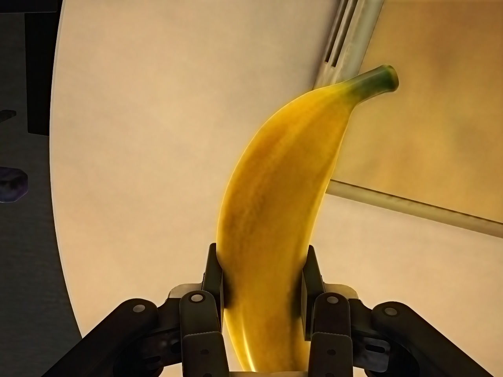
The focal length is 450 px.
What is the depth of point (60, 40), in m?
0.262
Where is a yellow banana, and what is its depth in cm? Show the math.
Pixel: (268, 288)
Edge pixels: (240, 363), (328, 86)
Span in the image = sqrt((328 - 240)^2 + (363 - 86)^2) = 291 px
Physical span ≈ 11.7 cm
Distance = focal length * physical span / span in the image = 450 * 11.7 / 291 = 18.1 cm
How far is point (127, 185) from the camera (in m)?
0.299
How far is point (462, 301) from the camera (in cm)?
33.9
